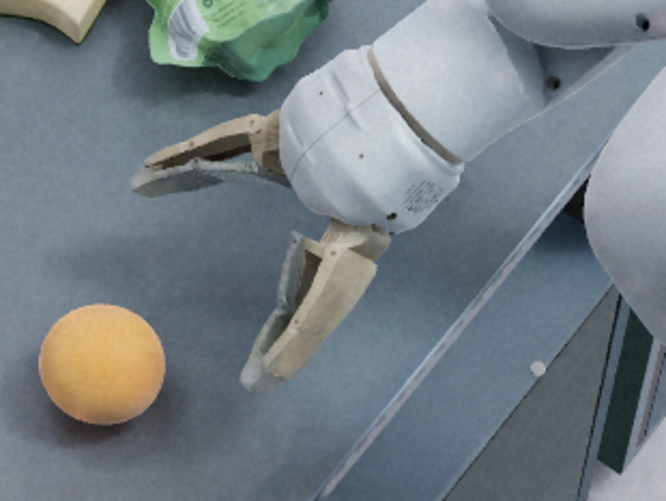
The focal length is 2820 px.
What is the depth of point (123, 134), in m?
1.686
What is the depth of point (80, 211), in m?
1.661
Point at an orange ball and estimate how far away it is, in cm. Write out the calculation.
Location: (95, 355)
Edges: (38, 364), (165, 364)
Span in pixels = 165 − 38 = 127 px
Actual span ≈ 7.0 cm
Distance from the camera = focal length × actual span ÷ span in pixels = 2820 × 7.0 ÷ 127 = 155.4 cm
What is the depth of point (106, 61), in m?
1.713
